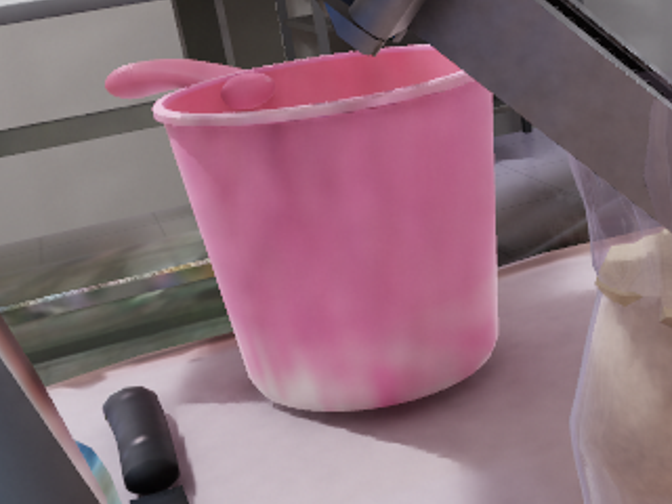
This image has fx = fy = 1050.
**Question:** Tell me the distance between the camera and the pink scoop at pixel (x=318, y=225). In metres, please.
**Answer:** 0.407 m

**Question:** Tell me the distance between the camera and pixel (x=446, y=154). In metres, please.
**Answer:** 0.412 m

**Question:** Tell me the distance between the camera and pixel (x=137, y=435). In metres, please.
**Answer:** 0.427 m

**Question:** Tell me the distance between the camera and pixel (x=509, y=89). In metres, please.
**Answer:** 0.236 m

